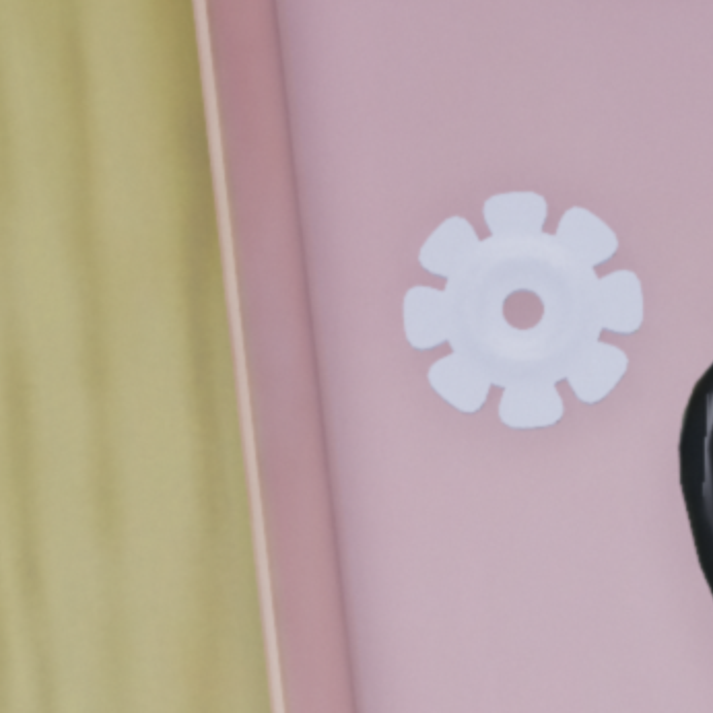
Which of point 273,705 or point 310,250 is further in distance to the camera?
point 310,250

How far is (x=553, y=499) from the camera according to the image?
69.4 centimetres

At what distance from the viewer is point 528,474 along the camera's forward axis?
69.5cm

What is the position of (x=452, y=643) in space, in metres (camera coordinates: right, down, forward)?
(0.013, 0.038, 0.691)

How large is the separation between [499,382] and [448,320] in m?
0.011

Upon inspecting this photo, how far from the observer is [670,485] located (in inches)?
27.32

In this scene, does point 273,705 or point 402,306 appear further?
point 402,306

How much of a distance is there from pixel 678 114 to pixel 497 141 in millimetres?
25

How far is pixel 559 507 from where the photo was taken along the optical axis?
27.32 inches

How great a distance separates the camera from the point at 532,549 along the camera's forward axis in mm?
693

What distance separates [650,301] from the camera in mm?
698

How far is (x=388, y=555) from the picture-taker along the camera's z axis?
0.694m

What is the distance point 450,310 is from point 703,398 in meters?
0.156

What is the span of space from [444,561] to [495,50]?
70 millimetres

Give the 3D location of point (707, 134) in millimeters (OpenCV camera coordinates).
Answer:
(47, -30, 702)

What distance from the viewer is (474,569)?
693 mm
